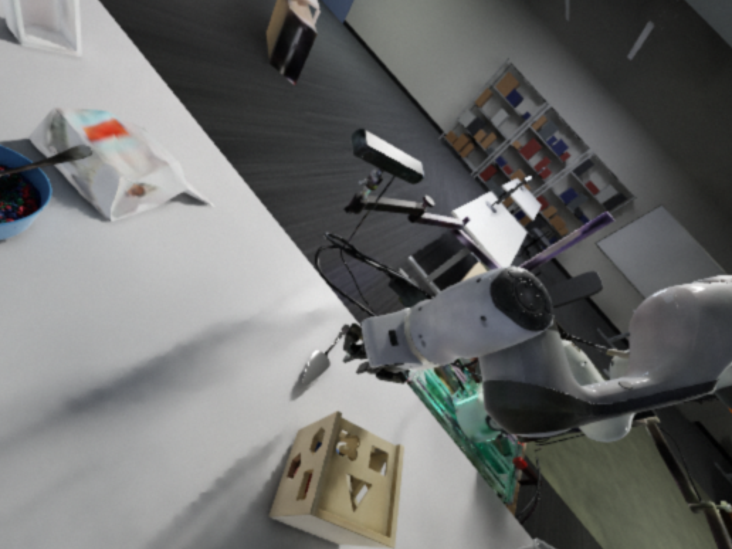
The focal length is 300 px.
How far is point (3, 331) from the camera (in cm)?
40.5
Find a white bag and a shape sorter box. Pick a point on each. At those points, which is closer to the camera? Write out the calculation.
White bag: at (118, 170), depth ≈ 55.1 cm
Shape sorter box: at (366, 451), depth ≈ 47.1 cm
Comparison: 47.1 < 55.1
Closer to the camera: shape sorter box
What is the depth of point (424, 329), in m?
0.355
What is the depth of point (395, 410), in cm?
71.9
